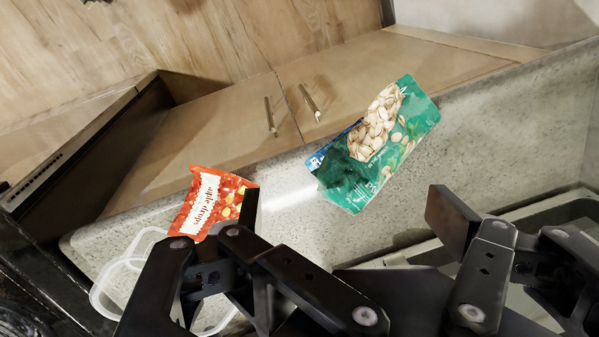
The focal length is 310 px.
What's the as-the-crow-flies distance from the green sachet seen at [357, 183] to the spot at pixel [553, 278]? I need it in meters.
They're about 0.299m apart.
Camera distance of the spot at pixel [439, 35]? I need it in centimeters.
The spot at pixel [439, 35] sits about 82.4cm away.
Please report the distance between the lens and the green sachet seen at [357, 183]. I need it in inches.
The camera is 16.2in from the green sachet seen at [357, 183].
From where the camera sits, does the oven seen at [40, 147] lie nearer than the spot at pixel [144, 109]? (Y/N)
Y
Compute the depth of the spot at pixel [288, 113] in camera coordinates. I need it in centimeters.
70.1cm, roughly.
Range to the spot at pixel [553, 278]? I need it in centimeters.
I'd say 11.4cm.
